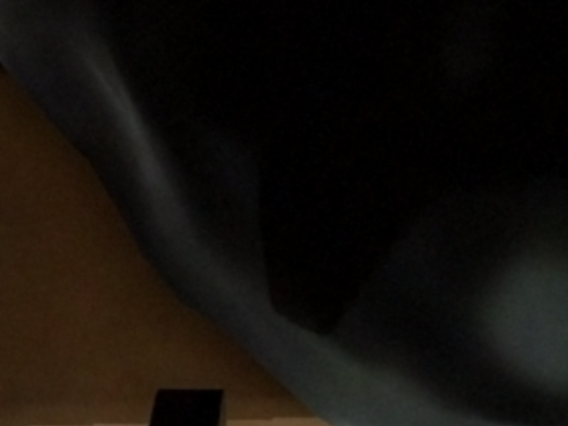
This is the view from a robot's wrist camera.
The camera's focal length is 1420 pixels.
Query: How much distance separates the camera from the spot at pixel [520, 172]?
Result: 15.9 centimetres
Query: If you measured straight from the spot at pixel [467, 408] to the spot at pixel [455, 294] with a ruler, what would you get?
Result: 1.7 centimetres
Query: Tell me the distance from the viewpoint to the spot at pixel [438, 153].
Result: 16.4 centimetres
